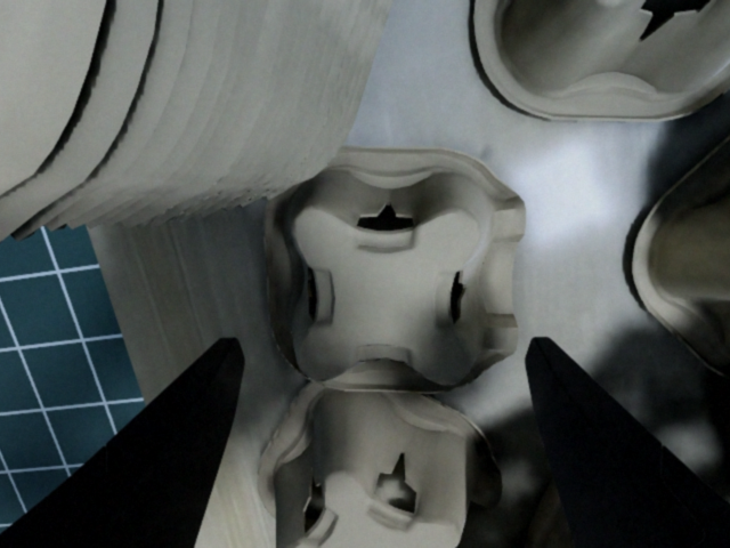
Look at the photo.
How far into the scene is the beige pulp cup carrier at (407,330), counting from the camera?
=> 0.132 metres
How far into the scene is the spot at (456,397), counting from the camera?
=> 0.192 metres
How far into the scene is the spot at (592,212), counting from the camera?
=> 0.164 metres
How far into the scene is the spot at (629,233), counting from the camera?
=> 0.164 metres
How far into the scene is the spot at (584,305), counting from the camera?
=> 0.174 metres
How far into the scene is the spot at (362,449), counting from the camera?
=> 0.163 metres
